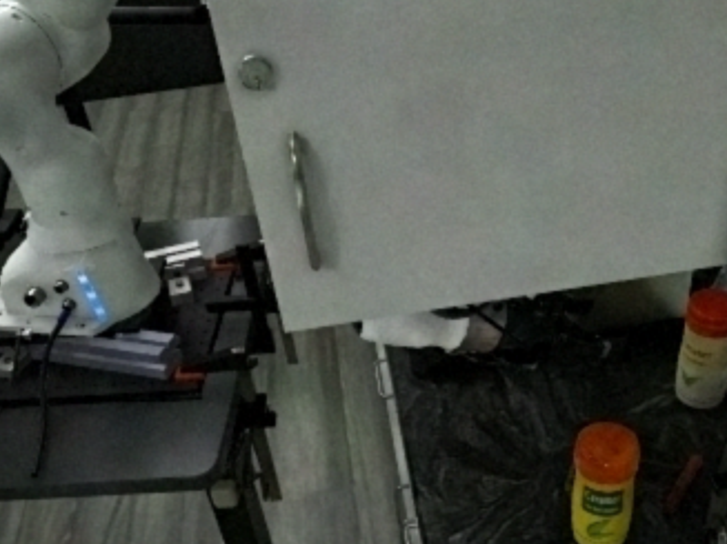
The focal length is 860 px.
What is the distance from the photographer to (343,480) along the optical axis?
7.701ft

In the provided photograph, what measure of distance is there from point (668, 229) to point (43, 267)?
77.9 centimetres

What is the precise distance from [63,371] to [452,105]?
74.3 centimetres

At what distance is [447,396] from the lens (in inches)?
51.61

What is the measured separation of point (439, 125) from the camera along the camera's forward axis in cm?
64.9

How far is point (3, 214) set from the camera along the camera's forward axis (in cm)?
151.1

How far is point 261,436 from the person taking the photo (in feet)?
3.881

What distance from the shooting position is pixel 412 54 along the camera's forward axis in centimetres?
61.7

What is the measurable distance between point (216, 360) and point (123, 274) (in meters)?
0.172

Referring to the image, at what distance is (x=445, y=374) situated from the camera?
1.343 meters

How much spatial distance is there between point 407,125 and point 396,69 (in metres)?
0.043

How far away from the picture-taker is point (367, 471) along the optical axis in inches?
93.04

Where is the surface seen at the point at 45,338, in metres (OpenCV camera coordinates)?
(-0.417, 0.091, 1.155)

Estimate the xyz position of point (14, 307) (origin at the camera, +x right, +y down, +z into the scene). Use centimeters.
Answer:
(-46.2, 5.1, 117.2)
